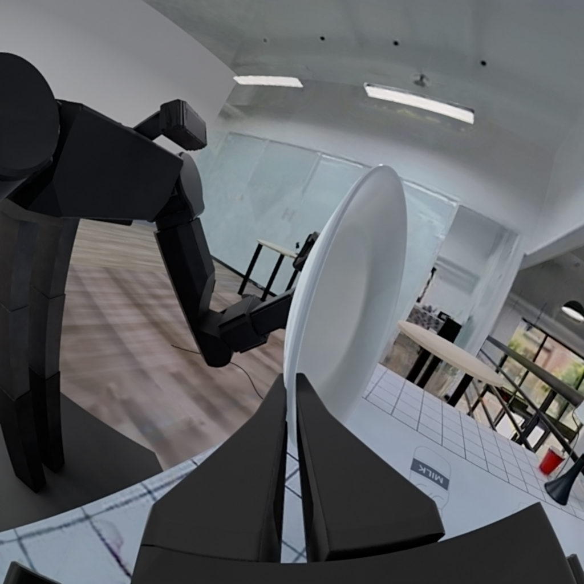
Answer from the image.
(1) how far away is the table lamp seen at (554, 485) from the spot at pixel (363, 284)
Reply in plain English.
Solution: About 80.3 cm, straight-line.
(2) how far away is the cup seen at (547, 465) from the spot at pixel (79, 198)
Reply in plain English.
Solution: About 112.4 cm, straight-line.
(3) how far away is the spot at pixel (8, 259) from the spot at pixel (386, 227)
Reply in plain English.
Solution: About 48.2 cm, straight-line.
